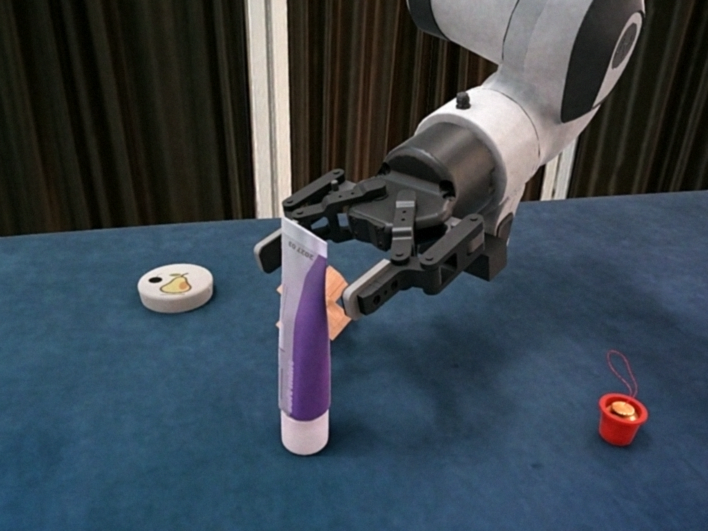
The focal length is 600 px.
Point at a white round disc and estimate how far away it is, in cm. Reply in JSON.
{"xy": [162, 292], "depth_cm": 57.3}
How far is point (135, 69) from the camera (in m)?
0.82
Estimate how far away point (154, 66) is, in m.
0.83
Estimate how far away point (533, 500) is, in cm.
38.6
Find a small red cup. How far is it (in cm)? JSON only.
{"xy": [621, 431], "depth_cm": 42.1}
